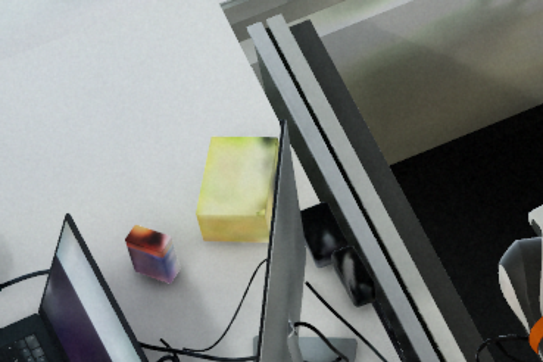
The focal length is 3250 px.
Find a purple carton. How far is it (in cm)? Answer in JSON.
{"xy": [158, 265], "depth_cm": 514.6}
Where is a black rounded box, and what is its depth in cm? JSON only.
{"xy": [359, 281], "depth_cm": 507.7}
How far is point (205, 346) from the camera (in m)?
5.098
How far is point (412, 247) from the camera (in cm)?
539.3
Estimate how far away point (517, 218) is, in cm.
612.2
